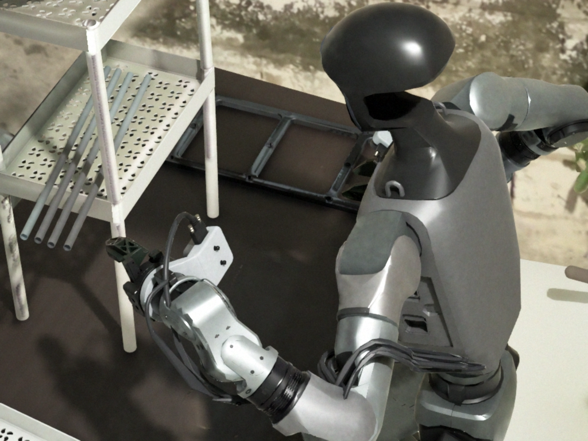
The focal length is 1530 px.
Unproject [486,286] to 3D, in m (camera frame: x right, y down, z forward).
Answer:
(0.224, 0.076, 1.781)

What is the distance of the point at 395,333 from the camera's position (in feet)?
5.343

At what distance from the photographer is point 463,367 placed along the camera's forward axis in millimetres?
1606

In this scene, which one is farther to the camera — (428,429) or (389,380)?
(428,429)

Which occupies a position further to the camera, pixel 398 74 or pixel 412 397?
pixel 412 397

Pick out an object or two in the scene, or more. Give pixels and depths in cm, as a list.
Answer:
- grey rod [70, 243]: 175.8 cm

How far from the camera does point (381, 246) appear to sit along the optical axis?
1.648 meters

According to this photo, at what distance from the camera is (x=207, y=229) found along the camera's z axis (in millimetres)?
1648

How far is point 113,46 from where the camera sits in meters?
2.091

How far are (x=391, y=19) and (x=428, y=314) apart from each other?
0.362m

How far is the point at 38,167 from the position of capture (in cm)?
193.6

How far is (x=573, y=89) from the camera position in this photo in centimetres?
194.4

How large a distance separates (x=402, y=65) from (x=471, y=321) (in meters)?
0.337

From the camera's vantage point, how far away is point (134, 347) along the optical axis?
202.2 cm

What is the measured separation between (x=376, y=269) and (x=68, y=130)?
54.5cm

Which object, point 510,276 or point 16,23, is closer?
point 16,23

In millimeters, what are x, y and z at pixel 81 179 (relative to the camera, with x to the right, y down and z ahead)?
(-258, -50, 1860)

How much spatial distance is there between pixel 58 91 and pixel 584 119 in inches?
26.99
